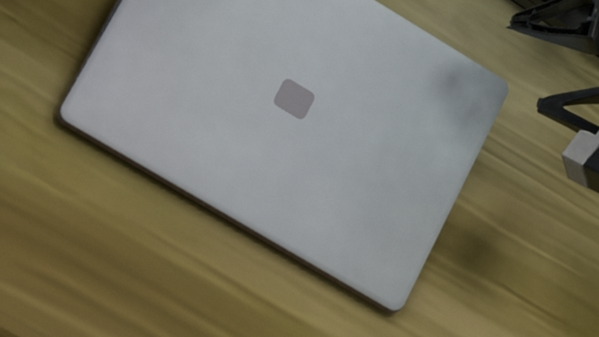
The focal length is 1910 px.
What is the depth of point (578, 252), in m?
1.590
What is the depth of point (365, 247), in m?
1.465
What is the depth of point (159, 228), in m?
1.421
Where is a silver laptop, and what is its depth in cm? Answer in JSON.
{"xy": [371, 182], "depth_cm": 147.6}
